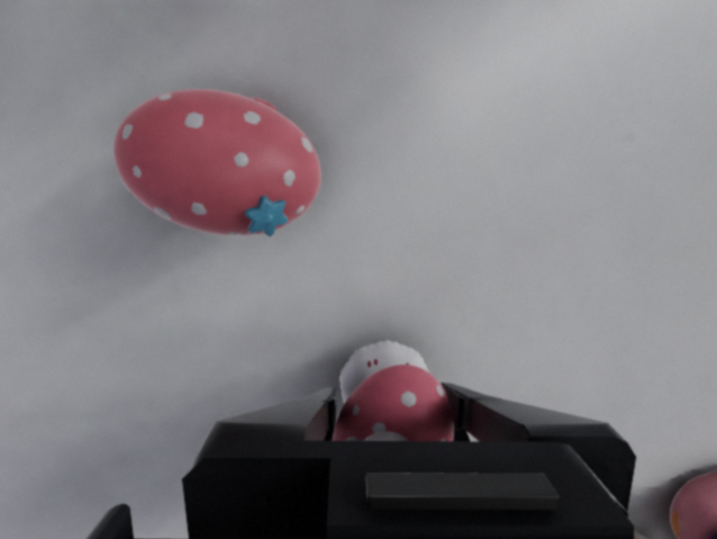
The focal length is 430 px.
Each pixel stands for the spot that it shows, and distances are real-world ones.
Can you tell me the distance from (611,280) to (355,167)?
0.365ft

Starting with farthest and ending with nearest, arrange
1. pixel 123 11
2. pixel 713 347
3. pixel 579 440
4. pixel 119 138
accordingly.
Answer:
pixel 713 347
pixel 123 11
pixel 119 138
pixel 579 440

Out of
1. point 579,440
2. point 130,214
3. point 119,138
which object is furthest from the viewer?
point 130,214

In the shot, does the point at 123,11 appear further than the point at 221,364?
No

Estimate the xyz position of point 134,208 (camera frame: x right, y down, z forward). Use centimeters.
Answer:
(-8.3, -2.2, 15.9)

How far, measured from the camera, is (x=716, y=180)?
0.517 ft

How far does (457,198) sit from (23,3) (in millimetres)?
155

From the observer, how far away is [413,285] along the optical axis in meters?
0.171

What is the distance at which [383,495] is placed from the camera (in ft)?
0.197

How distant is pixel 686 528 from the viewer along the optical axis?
20.1 cm

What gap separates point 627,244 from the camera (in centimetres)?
16.6

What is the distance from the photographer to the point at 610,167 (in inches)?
6.12

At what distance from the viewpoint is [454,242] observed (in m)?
0.165

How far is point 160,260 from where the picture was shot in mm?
166

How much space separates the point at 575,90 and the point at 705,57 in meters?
0.042

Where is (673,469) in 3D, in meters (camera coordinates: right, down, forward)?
(0.152, 0.097, 0.208)

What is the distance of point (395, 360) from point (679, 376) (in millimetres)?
131

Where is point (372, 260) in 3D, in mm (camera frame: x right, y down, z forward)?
(5, -3, 167)

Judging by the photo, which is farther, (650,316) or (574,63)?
(650,316)

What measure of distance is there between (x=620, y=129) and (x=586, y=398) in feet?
0.376

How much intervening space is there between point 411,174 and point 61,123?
4.83 inches

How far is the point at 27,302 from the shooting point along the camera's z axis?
17.2 centimetres
